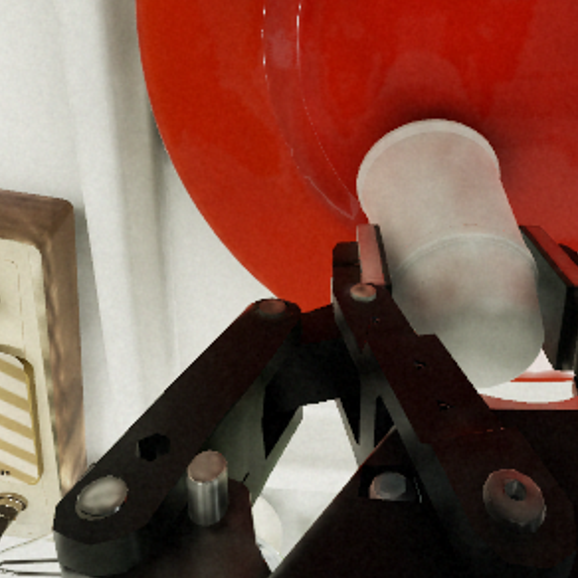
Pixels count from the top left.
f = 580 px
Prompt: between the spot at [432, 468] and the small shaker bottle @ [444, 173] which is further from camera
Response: That would be the small shaker bottle @ [444, 173].

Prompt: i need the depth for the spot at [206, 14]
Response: 14.9cm from the camera.

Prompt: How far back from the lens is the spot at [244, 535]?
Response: Its depth is about 8.5cm.

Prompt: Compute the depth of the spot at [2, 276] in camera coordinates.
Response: Depth: 21.4cm.

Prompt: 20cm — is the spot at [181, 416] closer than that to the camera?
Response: yes

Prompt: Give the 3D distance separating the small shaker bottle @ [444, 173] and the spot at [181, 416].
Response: Somewhere around 9.5cm.

